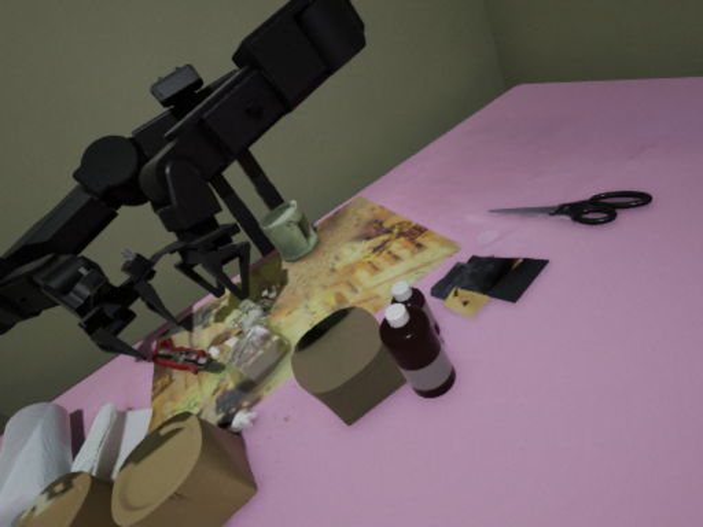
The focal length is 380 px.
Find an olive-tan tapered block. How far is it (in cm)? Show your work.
Location: (165, 492)
Opposite edges: (119, 469), (251, 469)
Size in pixels = 251 - 119 = 132 px
Physical size ≈ 12.2 cm
Distance = focal length * physical size / size in pixels = 380 * 12.2 / 132 = 35.1 cm
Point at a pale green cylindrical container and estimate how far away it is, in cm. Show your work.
Location: (294, 242)
Opposite edges: (272, 244), (307, 221)
Size in pixels = sqrt((307 - 272)^2 + (244 - 221)^2) = 42 px
Physical size ≈ 7.8 cm
Distance = focal length * physical size / size in pixels = 380 * 7.8 / 42 = 70.6 cm
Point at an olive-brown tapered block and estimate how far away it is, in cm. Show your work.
Location: (349, 357)
Opposite edges: (316, 323), (378, 404)
Size in pixels = sqrt((378 - 316)^2 + (404 - 323)^2) = 102 px
Physical size ≈ 10.6 cm
Distance = focal length * physical size / size in pixels = 380 * 10.6 / 102 = 39.5 cm
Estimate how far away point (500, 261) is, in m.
0.450
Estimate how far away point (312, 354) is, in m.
0.386
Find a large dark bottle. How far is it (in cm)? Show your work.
Location: (418, 354)
Opposite edges: (395, 361), (439, 338)
Size in pixels = sqrt((439 - 395)^2 + (361 - 338)^2) = 50 px
Physical size ≈ 4.3 cm
Distance = focal length * physical size / size in pixels = 380 * 4.3 / 50 = 32.7 cm
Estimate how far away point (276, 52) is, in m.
0.510
